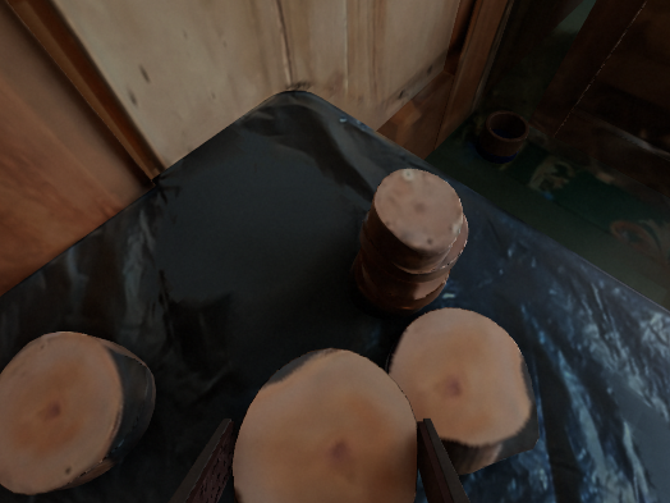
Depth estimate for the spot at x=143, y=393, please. roughly 211 millimeters
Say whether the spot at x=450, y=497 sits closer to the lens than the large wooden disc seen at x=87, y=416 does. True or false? true
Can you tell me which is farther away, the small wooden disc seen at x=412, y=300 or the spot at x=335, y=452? the small wooden disc seen at x=412, y=300
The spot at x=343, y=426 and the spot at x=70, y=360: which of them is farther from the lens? the spot at x=70, y=360
